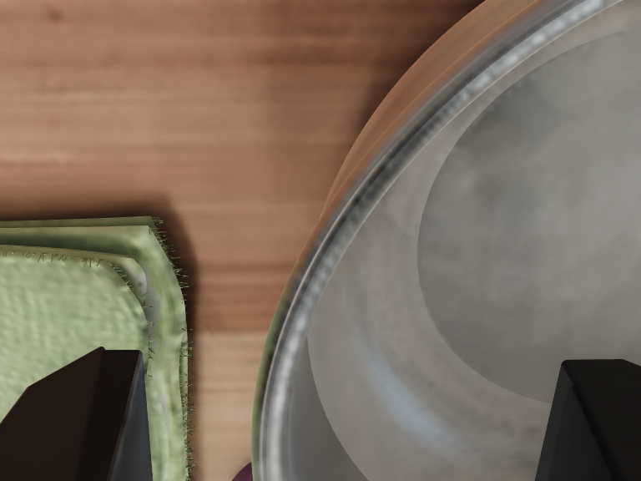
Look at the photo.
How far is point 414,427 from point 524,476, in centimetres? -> 2.4 cm
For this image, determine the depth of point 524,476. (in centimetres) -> 14.9 cm
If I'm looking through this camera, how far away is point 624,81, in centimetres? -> 11.8 cm
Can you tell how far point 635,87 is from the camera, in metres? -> 0.118 m
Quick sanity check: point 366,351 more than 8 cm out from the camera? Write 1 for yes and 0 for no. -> 1
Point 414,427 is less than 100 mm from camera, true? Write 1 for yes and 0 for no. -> 0
